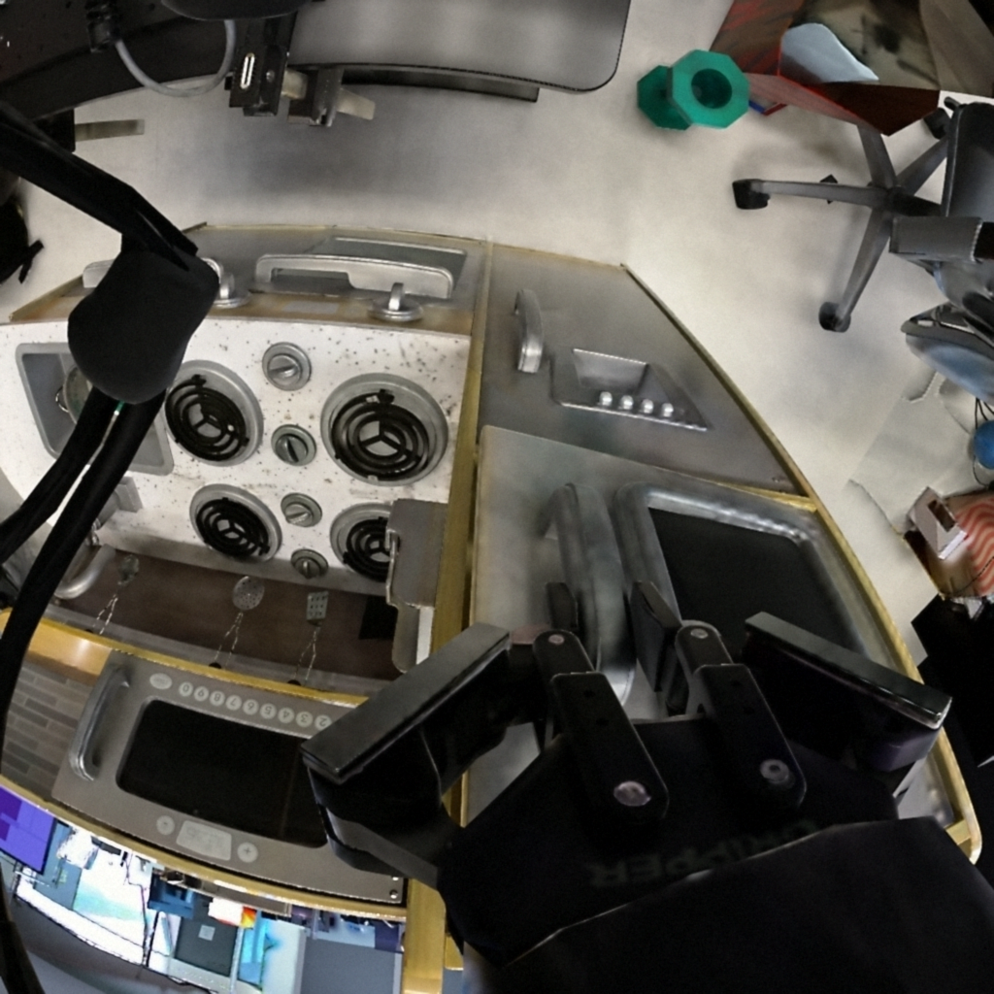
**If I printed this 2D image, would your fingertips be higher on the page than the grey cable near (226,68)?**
No

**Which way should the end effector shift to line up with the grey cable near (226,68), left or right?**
Left

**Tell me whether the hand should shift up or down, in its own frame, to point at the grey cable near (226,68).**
Up

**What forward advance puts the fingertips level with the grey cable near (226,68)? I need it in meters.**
Approx. 0.045 m

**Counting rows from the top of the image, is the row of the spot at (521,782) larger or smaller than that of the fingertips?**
Larger

